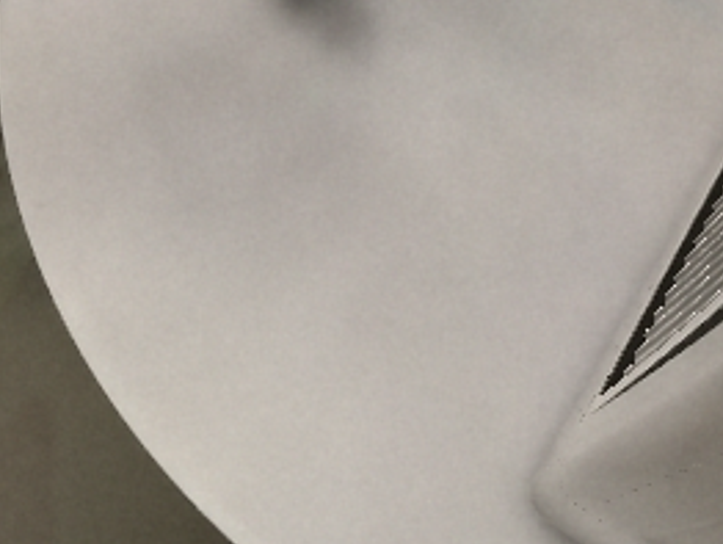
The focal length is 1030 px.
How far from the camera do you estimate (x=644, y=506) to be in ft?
1.42

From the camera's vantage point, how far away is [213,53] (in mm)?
632

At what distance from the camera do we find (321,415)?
0.57 meters

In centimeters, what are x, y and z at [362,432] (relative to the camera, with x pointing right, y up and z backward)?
(0.0, -8.4, -56.5)

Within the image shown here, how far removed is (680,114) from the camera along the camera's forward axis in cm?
63.5

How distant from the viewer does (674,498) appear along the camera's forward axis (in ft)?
1.32

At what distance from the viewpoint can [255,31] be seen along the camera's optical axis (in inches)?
25.12

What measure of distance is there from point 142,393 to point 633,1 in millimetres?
388

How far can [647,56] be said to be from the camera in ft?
2.12

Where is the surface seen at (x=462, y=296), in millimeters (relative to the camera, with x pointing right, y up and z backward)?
(56, -13, -592)

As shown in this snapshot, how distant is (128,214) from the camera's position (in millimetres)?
596

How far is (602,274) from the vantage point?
60.0cm

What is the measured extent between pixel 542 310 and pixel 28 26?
360 mm

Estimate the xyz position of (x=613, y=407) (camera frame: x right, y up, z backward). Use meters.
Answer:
(0.106, -0.056, -0.457)

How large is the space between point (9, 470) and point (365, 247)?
838 millimetres
